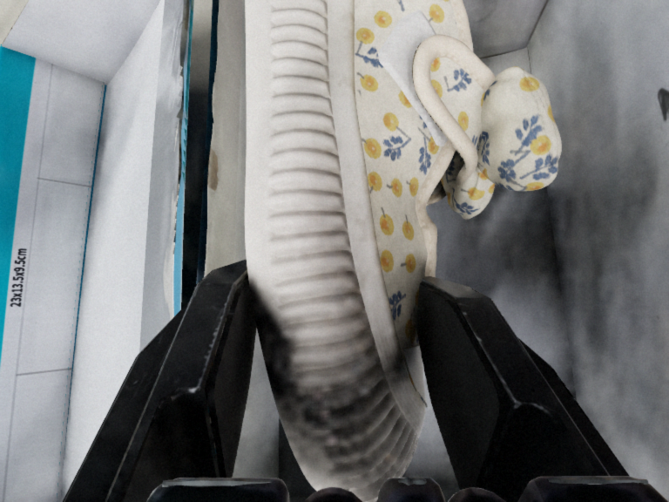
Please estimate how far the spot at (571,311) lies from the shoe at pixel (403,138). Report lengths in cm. Around 12.9 cm
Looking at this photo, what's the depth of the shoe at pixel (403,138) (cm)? Around 9.7 cm
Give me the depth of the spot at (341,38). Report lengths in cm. Around 9.5 cm
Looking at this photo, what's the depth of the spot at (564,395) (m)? Around 0.066 m
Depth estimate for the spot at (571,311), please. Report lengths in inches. Around 6.9 in
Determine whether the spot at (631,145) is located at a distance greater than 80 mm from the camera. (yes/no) Yes
